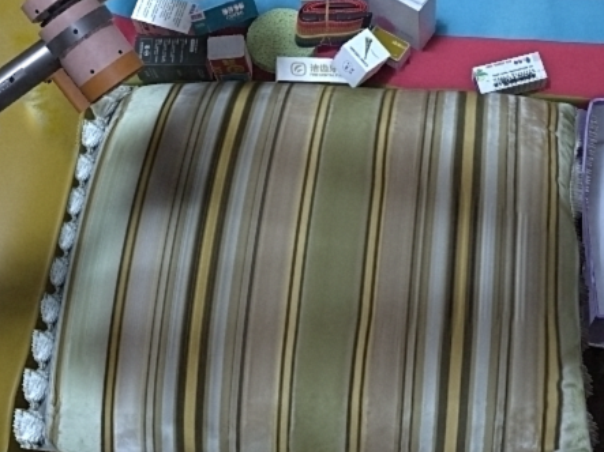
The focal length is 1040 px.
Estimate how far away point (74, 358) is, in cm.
101.4
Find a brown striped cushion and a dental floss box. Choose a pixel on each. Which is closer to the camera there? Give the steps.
Brown striped cushion: at (235, 207), depth ≈ 99.9 cm
Dental floss box: at (318, 68), depth ≈ 113.1 cm
Compare the depths: 99.9 < 113.1
Closer to the camera: brown striped cushion
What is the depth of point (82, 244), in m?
1.066
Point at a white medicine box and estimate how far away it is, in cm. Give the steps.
Location: (169, 8)
Edges: (135, 9), (190, 23)
Size in the image = √((190 − 135)² + (23 − 9)²) = 57 px
Real size ≈ 6.5 cm
Depth = focal length × real size ÷ size in the image = 1040 × 6.5 ÷ 57 = 118.6 cm
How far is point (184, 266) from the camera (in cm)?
98.5
